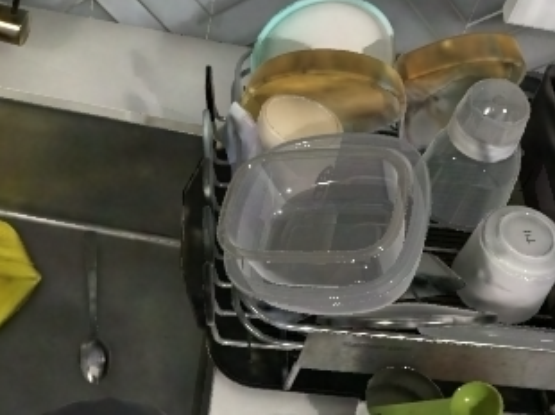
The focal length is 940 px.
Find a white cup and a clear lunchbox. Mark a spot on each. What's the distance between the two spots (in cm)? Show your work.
White cup: pixel (514, 288), depth: about 82.3 cm
Clear lunchbox: pixel (350, 192), depth: about 82.3 cm
Offset in the image plane: about 16.7 cm
Depth offset = 82.3 - 82.3 = 0.0 cm
Total distance = sqrt(offset in the image plane^2 + depth offset^2) = sqrt(16.7^2 + 0.0^2) = 16.7 cm
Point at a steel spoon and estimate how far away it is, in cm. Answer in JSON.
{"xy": [90, 349], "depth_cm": 113.7}
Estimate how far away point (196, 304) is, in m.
0.919
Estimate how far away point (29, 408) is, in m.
1.091
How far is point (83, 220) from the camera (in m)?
1.260
